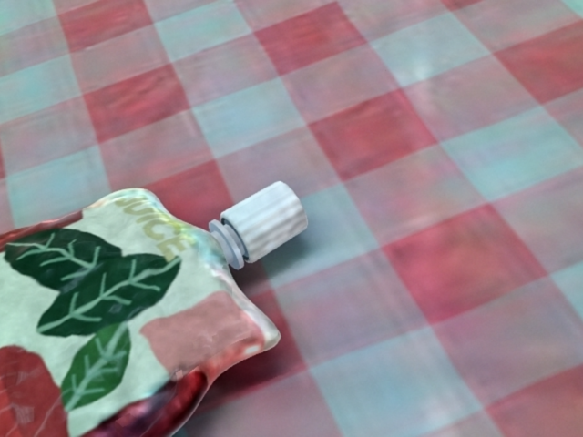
Looking through the camera, the point at (499, 348) is about 0.250 m away.
Out of the point at (551, 20) and the point at (216, 434), closest to the camera is the point at (216, 434).
Checking the point at (492, 191) against the point at (19, 85), the one with less depth is the point at (492, 191).
The Euclidean distance from the point at (216, 434) to the point at (19, 85) measures 0.182 m.
The z-distance from the camera to the point at (463, 23) is 0.350 m.
The direct distance between the point at (492, 191) and the point at (368, 218) works out to 0.034 m.
The distance from the camera to the point at (368, 218) is 0.292 m.
